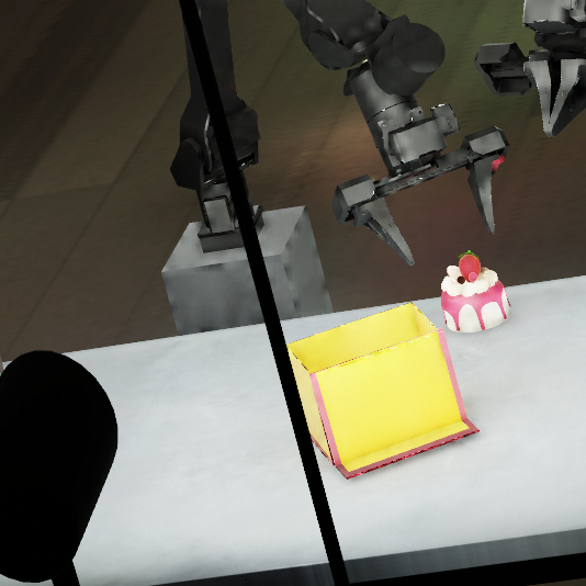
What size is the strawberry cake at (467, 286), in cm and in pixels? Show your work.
Physical size ≈ 8.4 cm
Opposite edges: (457, 256), (483, 330)
Apparent size = sqrt((483 - 457)^2 + (330 - 256)^2) = 78 px
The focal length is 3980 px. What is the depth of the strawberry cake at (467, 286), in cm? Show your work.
Distance from the camera = focal length * physical size / apparent size = 3980 * 8.4 / 78 = 428.6 cm
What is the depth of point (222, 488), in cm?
384.5
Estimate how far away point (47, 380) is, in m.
2.971
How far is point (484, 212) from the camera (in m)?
4.084
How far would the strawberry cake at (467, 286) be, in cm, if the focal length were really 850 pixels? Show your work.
Distance from the camera = focal length * physical size / apparent size = 850 * 8.4 / 78 = 91.5 cm
